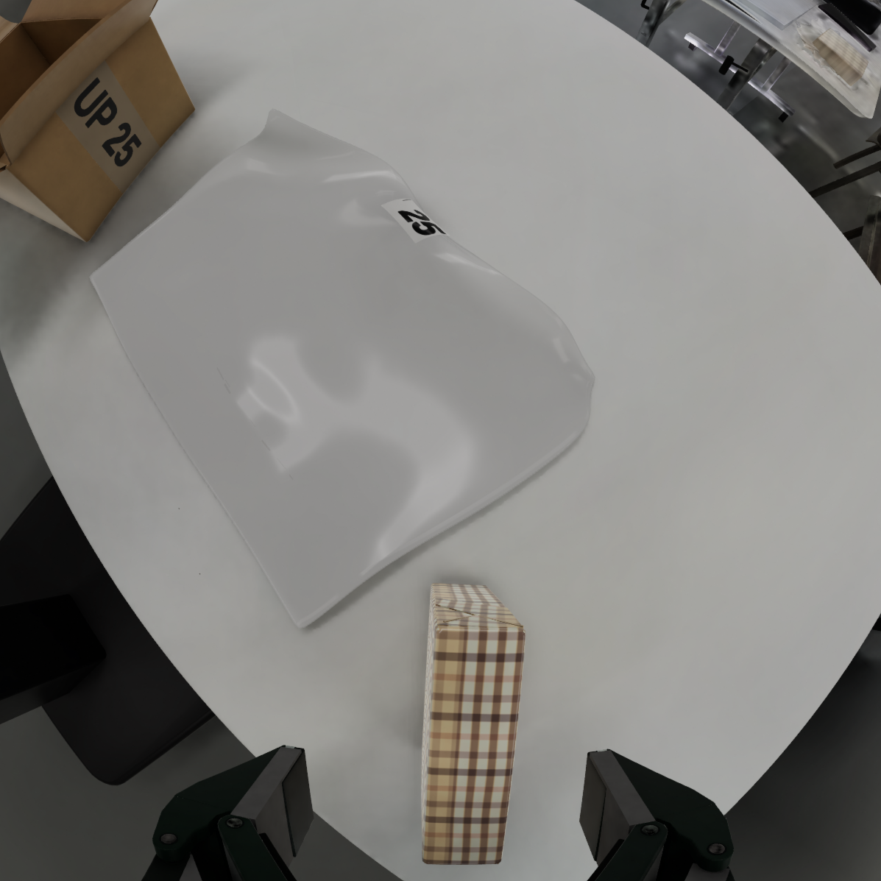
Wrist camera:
Operator: hmm, the translucent plastic packaging at (266,361)... left of my hand or right?
A) right
B) left
Robot: B
Operator: Before grasping the beige plaid box at (463,673), what lateral and vertical alignment move is needed?
A) right by 0.5 cm / down by 2.8 cm
B) right by 0.5 cm / up by 2.8 cm
Robot: B
Operator: What advance is still needed to bring the fingertips level with the translucent plastic packaging at (266,361)?
A) 11.5 cm
B) 6.7 cm
Robot: A
Operator: Compute the lateral displacement of the spot at pixel (607,87) from the center of the fingertips.
A) left by 12.5 cm
B) right by 12.5 cm
Robot: B
Operator: How far is the spot at pixel (322,130) from the end of the gripper fingers?
A) 37.0 cm
B) 17.6 cm
C) 25.5 cm
D) 53.5 cm
Robot: A
Operator: How far must the end effector move forward until its tips are level with the beige plaid box at (463,673)?
A) 4.5 cm
B) 9.4 cm
C) 19.9 cm
D) 2.1 cm
Robot: D
Operator: Camera distance of the spot at pixel (607,87)?
A) 114.2 cm
B) 218.0 cm
C) 31.3 cm
D) 59.8 cm
Robot: C
